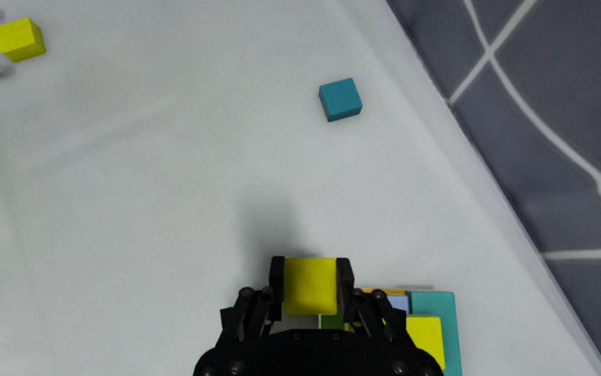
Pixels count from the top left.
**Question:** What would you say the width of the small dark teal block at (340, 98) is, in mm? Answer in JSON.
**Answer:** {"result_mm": 33}

